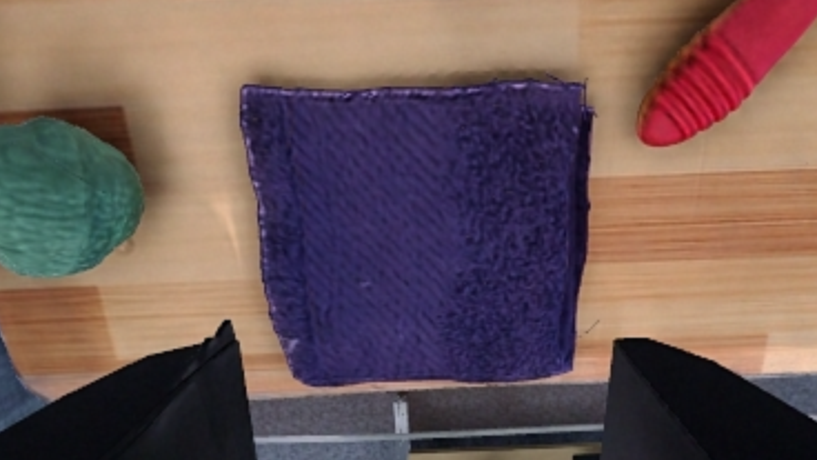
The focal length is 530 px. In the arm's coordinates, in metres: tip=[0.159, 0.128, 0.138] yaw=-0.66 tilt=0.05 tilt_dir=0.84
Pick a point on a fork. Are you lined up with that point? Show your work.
Fork: at (722, 56)
Where the gripper would land: (435, 232)
Gap right in the picture ≈ 0.083 m
Gap up in the picture ≈ 0.054 m
Picture right, in the arm's axes = (cos(yaw), sin(yaw)) = (cos(-0.66), sin(-0.66)) = (0.790, -0.613)
Picture up, in the arm's axes = (-sin(yaw), cos(yaw)) = (0.613, 0.790)
Move = gap right × picture right + gap up × picture up = 0.083 × (0.790, -0.613) + 0.054 × (0.613, 0.790) = (0.099, -0.008) m
Goal = tip + move = (0.159, 0.128) + (0.099, -0.008) = (0.258, 0.120) m
Distance to move = √(0.099² + (-0.008)²) = 0.099 m
Lined up (within 0.02 m)? 0.099 ≥ 0.02, so no
